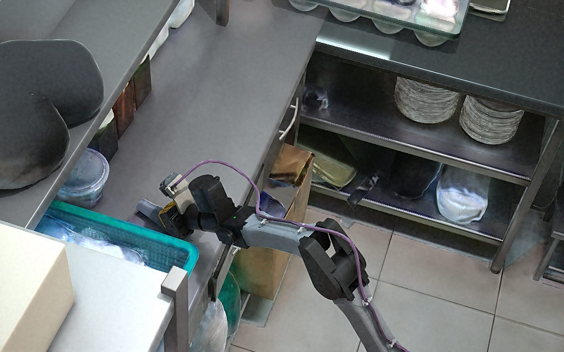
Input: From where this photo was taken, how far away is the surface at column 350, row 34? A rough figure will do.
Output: 8 feet
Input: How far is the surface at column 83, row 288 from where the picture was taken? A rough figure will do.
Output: 4 feet
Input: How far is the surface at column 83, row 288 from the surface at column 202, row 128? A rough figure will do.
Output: 4 feet
